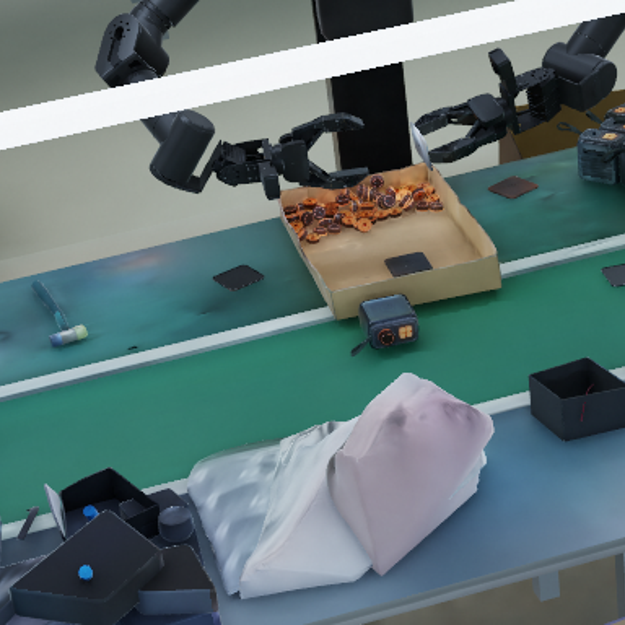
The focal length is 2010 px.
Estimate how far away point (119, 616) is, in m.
2.701
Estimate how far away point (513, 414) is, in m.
3.153
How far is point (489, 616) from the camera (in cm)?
389.2
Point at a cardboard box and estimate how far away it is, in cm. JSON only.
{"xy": [448, 235], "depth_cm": 371.4}
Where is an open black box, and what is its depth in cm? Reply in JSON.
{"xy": [590, 404], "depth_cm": 304.6}
